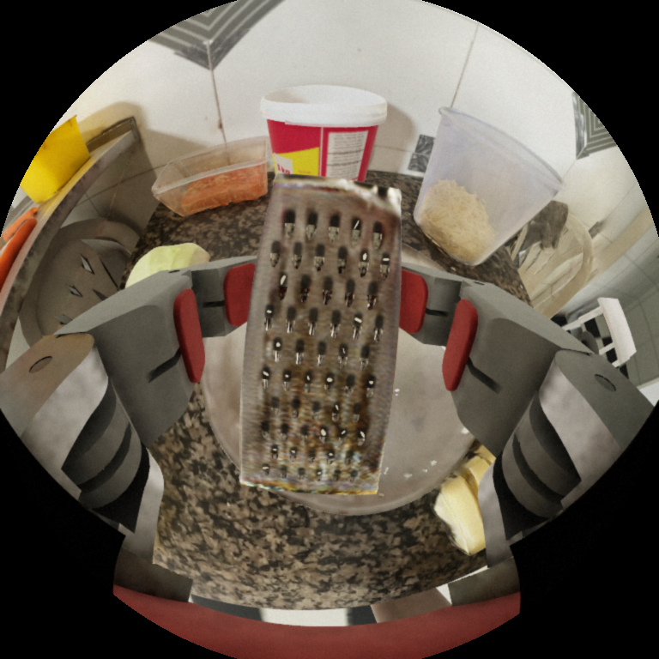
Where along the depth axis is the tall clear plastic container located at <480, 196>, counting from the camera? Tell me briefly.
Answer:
Looks like 211 millimeters.
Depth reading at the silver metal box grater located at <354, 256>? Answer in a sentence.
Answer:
The camera is 106 millimeters from the silver metal box grater located at <354, 256>.
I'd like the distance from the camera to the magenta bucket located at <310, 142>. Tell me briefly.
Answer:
The depth is 233 millimeters.
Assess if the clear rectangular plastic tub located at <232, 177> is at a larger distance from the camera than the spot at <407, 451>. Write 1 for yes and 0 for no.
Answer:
1
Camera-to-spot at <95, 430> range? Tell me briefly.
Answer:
It's 23 millimeters away.
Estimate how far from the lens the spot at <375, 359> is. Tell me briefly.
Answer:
Its depth is about 113 millimeters.
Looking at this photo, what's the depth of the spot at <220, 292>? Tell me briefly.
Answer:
Approximately 101 millimeters.
